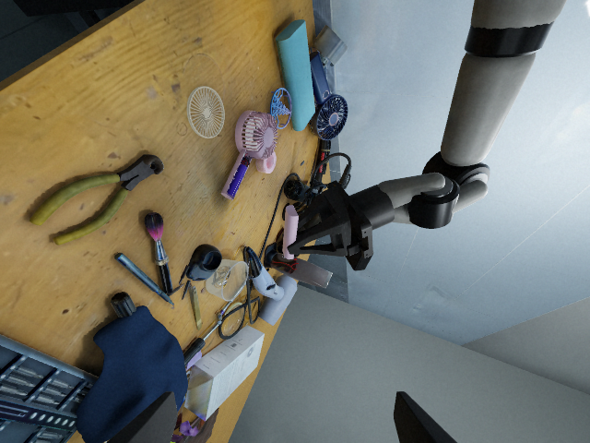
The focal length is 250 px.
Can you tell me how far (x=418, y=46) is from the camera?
0.50 metres

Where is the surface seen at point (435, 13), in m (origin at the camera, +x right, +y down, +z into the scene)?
(0.250, -0.370, 0.446)

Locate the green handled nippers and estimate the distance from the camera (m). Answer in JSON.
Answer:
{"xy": [132, 172], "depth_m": 0.242}

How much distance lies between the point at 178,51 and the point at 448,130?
0.32 metres

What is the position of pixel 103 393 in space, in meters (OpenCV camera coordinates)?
(-0.191, 0.171, 0.250)

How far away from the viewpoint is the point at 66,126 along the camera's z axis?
0.644 feet

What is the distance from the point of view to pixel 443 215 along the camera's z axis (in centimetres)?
31.0

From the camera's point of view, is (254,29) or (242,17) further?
(254,29)

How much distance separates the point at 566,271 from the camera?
0.84 m

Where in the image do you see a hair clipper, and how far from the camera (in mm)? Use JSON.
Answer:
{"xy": [313, 274], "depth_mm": 528}

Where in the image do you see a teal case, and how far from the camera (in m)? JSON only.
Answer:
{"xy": [302, 89], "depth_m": 0.478}

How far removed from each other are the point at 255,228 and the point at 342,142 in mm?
439

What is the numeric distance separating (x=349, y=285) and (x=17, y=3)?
2.00 metres

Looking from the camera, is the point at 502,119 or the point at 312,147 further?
the point at 312,147

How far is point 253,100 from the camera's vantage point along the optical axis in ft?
1.29

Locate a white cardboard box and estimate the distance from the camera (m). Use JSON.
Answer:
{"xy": [230, 367], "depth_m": 0.449}

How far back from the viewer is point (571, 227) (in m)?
0.69

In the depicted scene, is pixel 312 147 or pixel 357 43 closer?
pixel 357 43

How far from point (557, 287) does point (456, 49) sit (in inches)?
38.55

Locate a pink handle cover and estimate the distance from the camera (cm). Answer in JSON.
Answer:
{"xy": [290, 223], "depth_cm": 30.6}

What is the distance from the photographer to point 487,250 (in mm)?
914

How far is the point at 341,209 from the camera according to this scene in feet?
1.04
